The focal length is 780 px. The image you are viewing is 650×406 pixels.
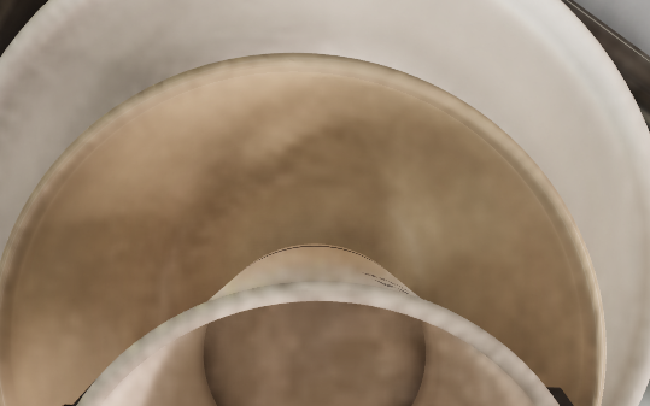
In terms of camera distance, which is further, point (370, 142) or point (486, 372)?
point (370, 142)

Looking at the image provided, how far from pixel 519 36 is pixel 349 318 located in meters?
0.078

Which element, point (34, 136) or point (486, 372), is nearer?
point (486, 372)

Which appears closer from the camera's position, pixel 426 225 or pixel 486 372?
pixel 486 372

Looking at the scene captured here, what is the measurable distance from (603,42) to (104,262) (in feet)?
0.419

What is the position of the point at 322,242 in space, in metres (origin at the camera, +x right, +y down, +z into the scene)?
(-0.001, 0.010, 0.199)

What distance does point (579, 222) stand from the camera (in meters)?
0.196

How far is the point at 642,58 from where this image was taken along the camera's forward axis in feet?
0.608

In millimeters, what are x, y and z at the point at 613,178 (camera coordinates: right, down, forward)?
(70, -6, 192)

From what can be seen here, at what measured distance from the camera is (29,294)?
158 millimetres

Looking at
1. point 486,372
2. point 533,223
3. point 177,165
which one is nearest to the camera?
point 486,372

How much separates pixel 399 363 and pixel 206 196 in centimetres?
6.1

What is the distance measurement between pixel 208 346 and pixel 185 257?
2.7cm

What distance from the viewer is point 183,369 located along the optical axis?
0.163m

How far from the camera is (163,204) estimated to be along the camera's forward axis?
0.187 metres

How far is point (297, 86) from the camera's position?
0.160 m

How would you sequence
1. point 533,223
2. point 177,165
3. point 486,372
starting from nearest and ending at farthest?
1. point 486,372
2. point 533,223
3. point 177,165

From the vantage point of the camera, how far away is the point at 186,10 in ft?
0.615

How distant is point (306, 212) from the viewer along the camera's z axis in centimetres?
19.7

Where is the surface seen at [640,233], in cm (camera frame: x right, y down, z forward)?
(7.8, 0.7, 19.3)

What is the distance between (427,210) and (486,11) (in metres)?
0.049

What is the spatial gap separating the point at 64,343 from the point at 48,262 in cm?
2.2

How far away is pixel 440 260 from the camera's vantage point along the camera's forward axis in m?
0.194
